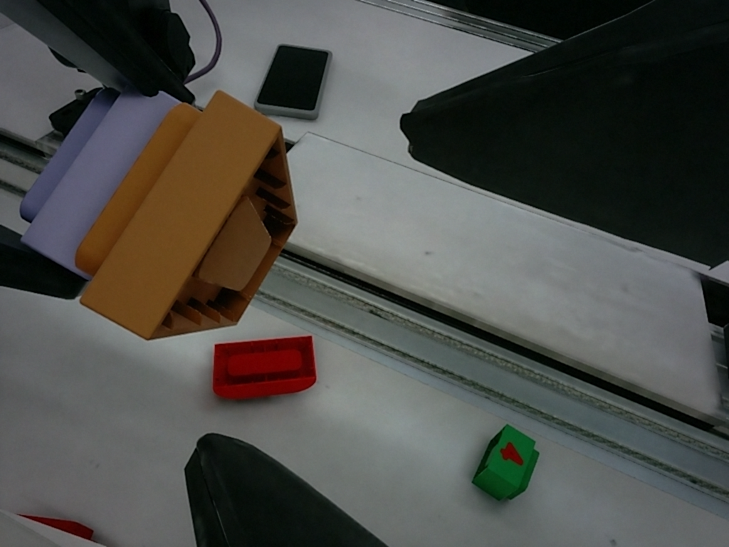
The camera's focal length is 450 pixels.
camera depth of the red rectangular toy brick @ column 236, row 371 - 28.6 cm
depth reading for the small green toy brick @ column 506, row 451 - 26.3 cm
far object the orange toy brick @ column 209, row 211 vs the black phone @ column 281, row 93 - the black phone
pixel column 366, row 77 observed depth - 56.9 cm
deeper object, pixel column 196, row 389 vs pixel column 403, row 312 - pixel column 403, row 312
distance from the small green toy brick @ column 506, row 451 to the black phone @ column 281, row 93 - 42.9 cm
